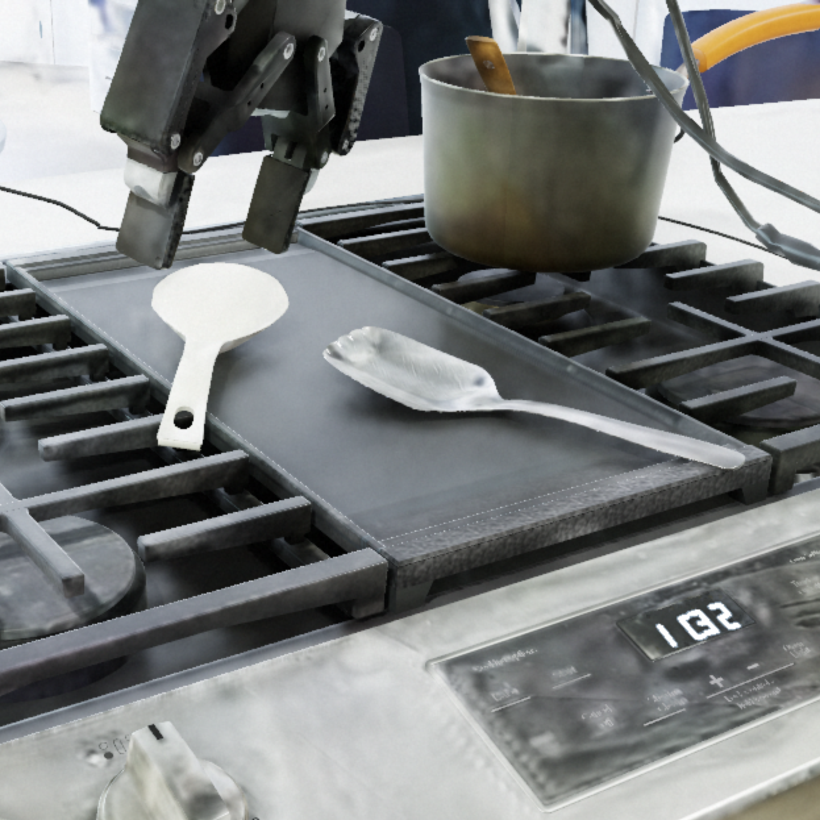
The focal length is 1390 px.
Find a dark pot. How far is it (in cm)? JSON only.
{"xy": [502, 199], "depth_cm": 95.2}
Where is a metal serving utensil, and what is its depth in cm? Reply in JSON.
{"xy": [398, 358], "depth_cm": 81.4}
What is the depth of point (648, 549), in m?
0.658
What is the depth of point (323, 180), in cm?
138.8
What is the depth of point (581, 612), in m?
0.614
